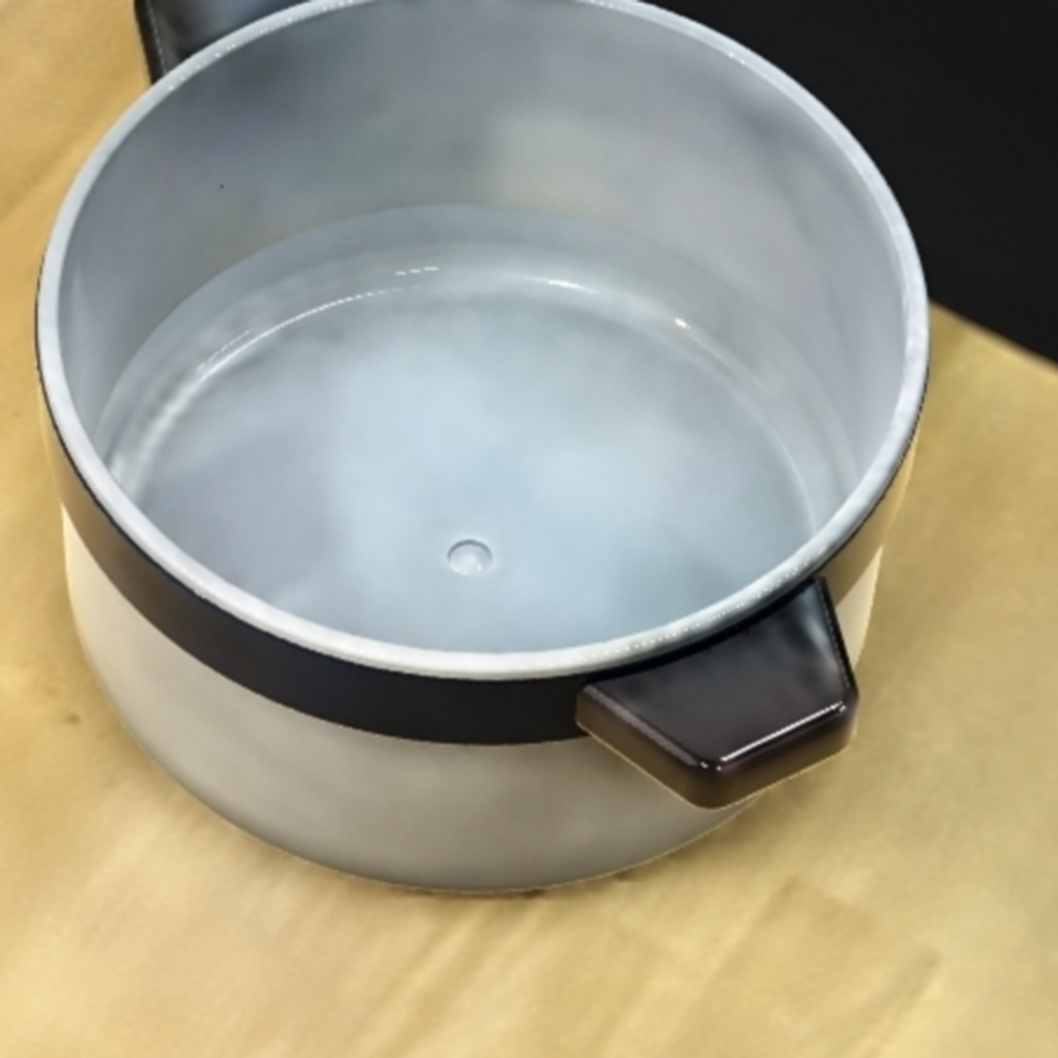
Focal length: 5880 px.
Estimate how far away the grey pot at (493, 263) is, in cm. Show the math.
Real span ≈ 12.0 cm
Opposite edges: (35, 353), (898, 510)
Span in the image = √((898 - 35)² + (510 - 353)²) = 877 px
Depth = focal length × real span / span in the image = 5880 × 12.0 / 877 = 80.5 cm
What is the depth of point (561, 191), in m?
0.881
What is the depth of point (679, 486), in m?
0.871
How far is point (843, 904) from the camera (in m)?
0.830
